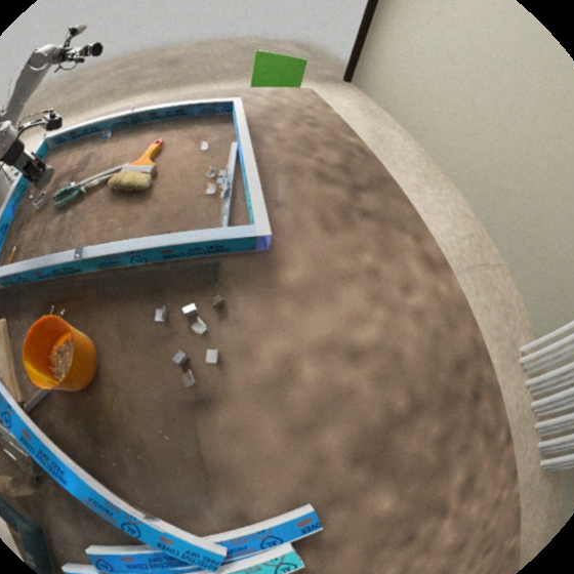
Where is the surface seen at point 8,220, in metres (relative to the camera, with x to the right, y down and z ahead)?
(-0.786, -0.190, 0.401)

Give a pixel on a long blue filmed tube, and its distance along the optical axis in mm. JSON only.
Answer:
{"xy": [42, 449], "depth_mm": 217}

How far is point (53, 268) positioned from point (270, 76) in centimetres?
175.7

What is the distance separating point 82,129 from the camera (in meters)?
0.562

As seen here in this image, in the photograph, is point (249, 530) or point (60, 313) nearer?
point (249, 530)

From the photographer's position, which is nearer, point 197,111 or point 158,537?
point 158,537

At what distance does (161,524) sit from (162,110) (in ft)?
3.391

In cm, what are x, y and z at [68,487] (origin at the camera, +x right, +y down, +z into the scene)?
(-33.5, 31.4, 20.5)

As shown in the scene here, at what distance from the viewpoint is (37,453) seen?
0.210m

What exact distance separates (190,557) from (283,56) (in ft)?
7.080

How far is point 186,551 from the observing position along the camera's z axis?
0.684 feet

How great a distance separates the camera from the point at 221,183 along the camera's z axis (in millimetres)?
564

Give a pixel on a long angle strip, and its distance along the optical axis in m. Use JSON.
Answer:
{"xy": [223, 216], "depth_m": 0.522}

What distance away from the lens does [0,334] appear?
29.0 centimetres

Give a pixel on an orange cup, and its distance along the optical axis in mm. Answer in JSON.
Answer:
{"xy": [81, 369], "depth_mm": 296}

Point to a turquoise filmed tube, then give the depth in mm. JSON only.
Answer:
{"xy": [269, 563], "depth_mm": 221}

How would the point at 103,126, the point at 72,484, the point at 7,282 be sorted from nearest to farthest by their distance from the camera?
the point at 72,484
the point at 7,282
the point at 103,126

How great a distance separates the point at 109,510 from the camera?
0.210 m

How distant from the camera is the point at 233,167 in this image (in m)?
0.596

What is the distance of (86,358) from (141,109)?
774 millimetres

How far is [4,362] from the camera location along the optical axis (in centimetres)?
27.0
